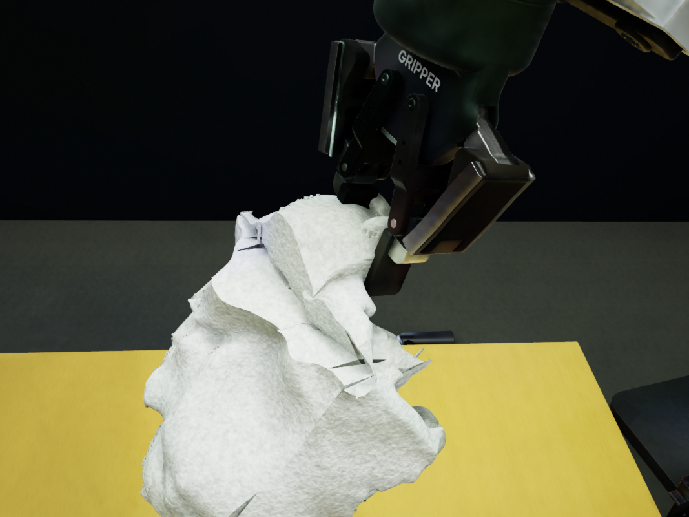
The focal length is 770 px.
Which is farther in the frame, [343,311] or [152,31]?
[152,31]

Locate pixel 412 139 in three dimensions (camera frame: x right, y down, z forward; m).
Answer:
(0.031, -0.054, 0.347)

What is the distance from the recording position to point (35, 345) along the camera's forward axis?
1.970m

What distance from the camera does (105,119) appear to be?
7.290 ft

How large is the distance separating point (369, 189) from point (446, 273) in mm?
1926

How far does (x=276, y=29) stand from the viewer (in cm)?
210.7

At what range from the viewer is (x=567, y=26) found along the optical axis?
7.122 feet

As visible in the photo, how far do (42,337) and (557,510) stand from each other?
5.116ft

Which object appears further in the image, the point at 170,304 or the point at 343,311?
the point at 170,304

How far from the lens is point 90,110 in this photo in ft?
7.227

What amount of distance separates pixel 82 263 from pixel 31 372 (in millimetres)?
1400

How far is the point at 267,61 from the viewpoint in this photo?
2.160 m

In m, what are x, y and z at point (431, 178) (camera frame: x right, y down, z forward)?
(0.041, -0.038, 0.361)

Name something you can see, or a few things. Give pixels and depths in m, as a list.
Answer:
- white towel (291, 326): 0.382 m

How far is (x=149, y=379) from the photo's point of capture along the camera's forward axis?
425mm

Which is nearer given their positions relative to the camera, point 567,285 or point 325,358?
point 325,358

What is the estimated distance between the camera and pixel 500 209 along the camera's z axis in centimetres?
34.1

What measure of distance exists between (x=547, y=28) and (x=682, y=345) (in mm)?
962
